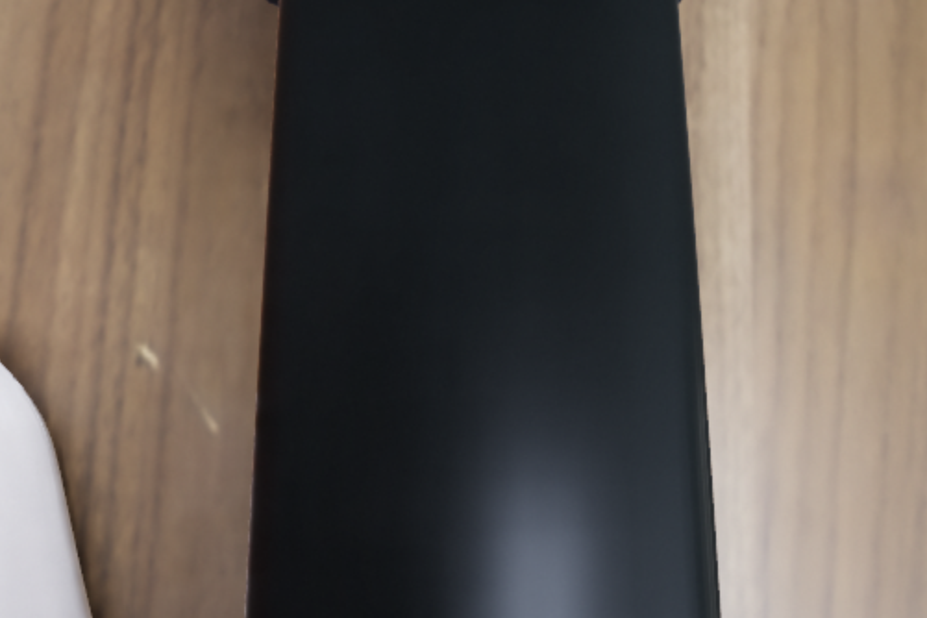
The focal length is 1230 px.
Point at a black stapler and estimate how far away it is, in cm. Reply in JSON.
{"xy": [413, 446], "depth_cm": 7.6}
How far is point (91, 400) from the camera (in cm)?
23.5
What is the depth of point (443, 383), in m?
0.08
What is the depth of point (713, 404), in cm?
23.5
